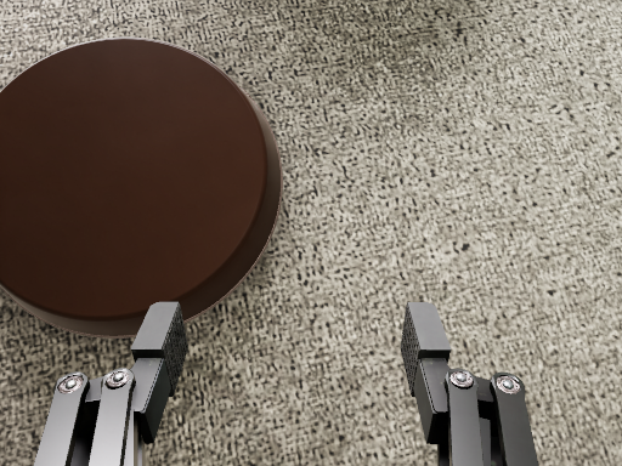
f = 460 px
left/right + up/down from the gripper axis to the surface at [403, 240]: 5.3 cm right, 3.5 cm down
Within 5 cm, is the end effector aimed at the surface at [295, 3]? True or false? false
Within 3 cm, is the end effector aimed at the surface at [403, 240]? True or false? false
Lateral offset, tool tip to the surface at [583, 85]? 16.1 cm right
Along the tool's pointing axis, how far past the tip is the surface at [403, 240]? 10.2 cm
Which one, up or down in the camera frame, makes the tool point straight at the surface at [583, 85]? up
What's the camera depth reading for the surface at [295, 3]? 26.6 cm
